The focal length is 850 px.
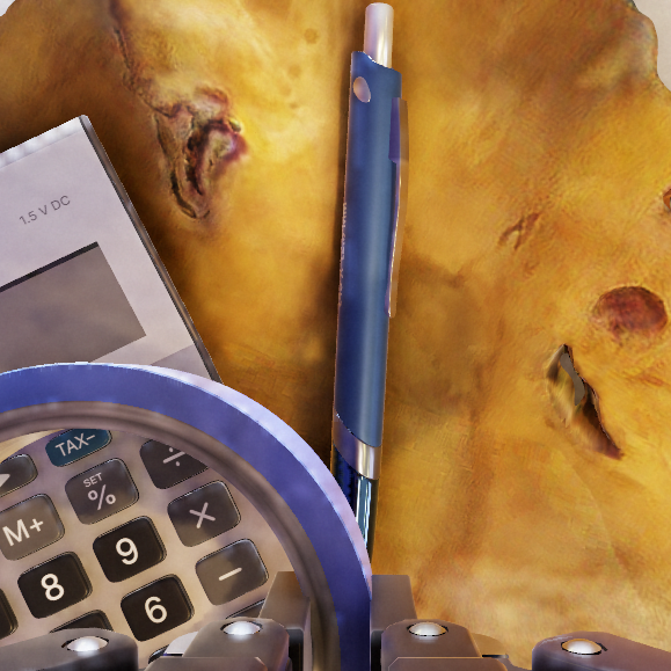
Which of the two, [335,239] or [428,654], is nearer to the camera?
[428,654]

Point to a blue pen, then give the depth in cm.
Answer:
[362, 366], 18.4 cm

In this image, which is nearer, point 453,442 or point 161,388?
point 161,388

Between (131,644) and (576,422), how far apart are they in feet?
0.371

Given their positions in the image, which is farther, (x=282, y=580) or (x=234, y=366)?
(x=234, y=366)

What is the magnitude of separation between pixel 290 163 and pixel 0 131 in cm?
6.5

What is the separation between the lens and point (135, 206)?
7.47 inches

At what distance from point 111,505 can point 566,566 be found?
0.099 m

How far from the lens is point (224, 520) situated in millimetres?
181

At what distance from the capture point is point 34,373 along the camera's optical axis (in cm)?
13.6

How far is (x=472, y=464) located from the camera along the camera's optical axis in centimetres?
19.1

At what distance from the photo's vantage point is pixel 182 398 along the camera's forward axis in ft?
0.443

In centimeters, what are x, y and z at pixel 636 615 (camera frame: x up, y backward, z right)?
(-5.8, -17.0, 6.2)

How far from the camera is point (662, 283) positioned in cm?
16.7

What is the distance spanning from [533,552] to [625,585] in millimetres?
20

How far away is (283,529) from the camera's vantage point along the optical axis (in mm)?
133

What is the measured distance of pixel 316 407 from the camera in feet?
0.668

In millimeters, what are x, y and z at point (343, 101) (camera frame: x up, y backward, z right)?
(53, -195, 2)
